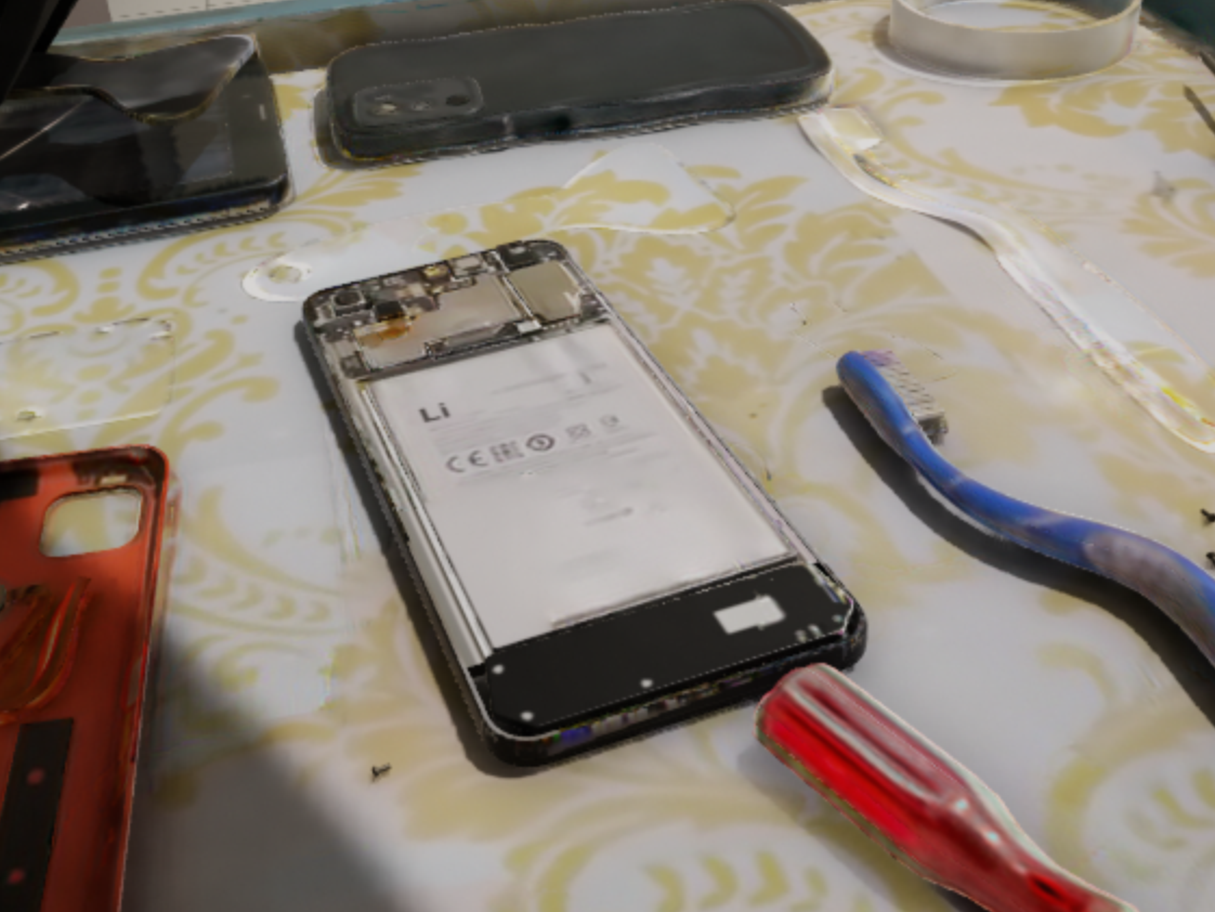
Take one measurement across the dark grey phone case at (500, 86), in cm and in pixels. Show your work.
Actual size ≈ 17.0 cm
Edge pixels: (327, 109), (822, 45)
Size in the image = √((822 − 327)² + (109 − 45)²) = 499 px
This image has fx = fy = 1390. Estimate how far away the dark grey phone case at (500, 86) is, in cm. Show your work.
Distance from the camera = focal length × actual size / size in the image = 1390 × 17.0 / 499 = 47.4 cm
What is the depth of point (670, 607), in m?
0.259
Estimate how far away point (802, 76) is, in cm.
45.3
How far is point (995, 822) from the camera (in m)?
0.209
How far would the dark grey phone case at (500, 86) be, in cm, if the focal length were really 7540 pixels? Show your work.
Distance from the camera = focal length × actual size / size in the image = 7540 × 17.0 / 499 = 256.9 cm
